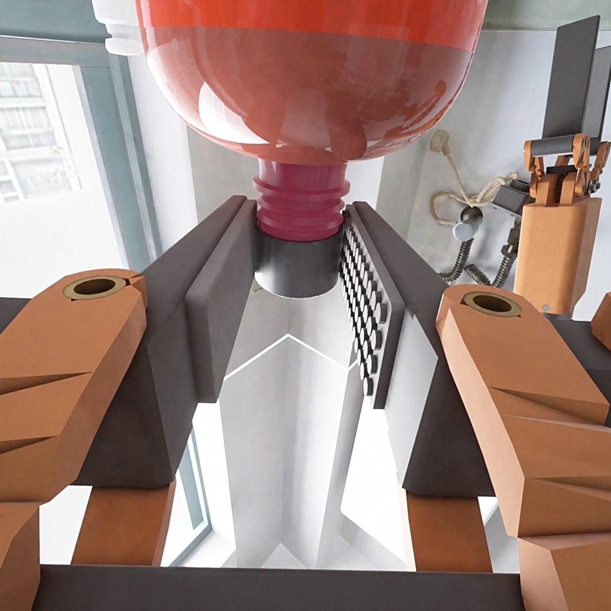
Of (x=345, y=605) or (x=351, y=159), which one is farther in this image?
(x=351, y=159)

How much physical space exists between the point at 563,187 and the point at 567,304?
0.086 metres

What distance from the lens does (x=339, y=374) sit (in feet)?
2.634

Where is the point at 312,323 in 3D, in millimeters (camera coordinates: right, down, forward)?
(15, 41, 795)

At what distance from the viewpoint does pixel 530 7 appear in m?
0.493

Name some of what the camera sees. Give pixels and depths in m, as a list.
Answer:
- black bottle cap (312, 270): 0.097 m

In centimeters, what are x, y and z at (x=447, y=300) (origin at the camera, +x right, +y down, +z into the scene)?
(1.6, -0.1, 4.1)

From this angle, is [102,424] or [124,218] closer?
[102,424]

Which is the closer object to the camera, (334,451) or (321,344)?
(321,344)

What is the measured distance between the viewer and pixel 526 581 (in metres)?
0.019

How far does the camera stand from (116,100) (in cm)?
49.6

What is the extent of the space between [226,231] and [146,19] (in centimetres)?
3.8

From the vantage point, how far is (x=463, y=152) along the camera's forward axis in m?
0.631

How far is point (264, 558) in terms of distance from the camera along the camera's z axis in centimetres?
139.2

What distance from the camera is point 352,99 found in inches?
2.24

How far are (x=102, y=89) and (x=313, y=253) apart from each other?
546 millimetres

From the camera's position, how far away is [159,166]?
1.731 ft

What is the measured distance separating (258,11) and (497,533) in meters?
1.203
